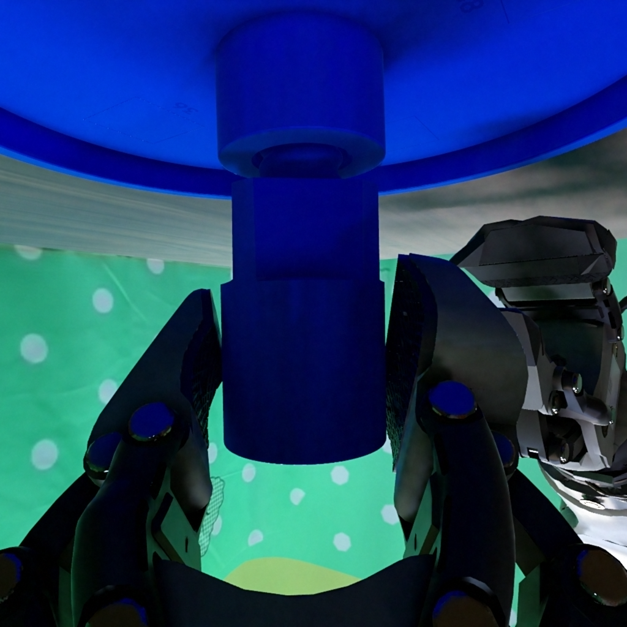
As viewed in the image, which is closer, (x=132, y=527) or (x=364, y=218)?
(x=132, y=527)

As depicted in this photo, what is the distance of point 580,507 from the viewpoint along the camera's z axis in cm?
27.6

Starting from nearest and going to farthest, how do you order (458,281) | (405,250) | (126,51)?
(458,281)
(126,51)
(405,250)

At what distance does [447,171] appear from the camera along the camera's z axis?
19.2 cm

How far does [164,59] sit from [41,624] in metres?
0.120

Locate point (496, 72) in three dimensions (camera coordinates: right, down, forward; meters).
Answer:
(0.051, -0.067, 0.127)

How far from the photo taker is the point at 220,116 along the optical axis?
110mm

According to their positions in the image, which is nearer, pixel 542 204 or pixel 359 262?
pixel 359 262

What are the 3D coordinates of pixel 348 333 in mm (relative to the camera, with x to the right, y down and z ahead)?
(8, 4, 103)

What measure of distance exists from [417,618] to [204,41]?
0.122 m

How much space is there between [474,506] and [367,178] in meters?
0.171

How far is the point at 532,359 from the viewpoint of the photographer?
170 mm

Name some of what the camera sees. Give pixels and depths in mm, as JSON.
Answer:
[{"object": "blue column", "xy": [300, 267], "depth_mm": 104}]

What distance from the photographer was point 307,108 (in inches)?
3.88

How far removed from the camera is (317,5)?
0.097 metres

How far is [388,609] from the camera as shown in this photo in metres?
0.062

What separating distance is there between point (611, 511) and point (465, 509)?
0.267 meters

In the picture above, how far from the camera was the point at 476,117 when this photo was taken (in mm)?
157
